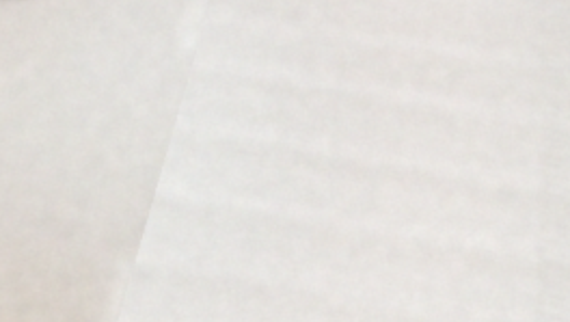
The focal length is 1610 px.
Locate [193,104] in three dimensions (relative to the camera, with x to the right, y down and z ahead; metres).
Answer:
(-0.034, -0.021, 0.597)

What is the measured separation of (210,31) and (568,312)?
18.3 centimetres

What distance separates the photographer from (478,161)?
0.589m

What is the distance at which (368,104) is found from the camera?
60.7cm

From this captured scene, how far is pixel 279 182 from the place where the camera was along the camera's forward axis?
22.43 inches

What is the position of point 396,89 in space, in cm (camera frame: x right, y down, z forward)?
(4.2, -2.7, 61.5)

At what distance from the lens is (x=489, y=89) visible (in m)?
0.620

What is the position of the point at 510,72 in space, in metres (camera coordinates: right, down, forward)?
(0.086, -0.034, 0.629)

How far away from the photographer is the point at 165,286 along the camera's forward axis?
1.728 feet

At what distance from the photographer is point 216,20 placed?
637mm

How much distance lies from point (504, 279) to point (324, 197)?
0.068m

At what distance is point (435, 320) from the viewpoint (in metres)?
0.528

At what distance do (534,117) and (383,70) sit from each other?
5.9 cm

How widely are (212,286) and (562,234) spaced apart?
0.124m

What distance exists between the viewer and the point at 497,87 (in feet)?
2.039

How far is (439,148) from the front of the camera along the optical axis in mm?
592
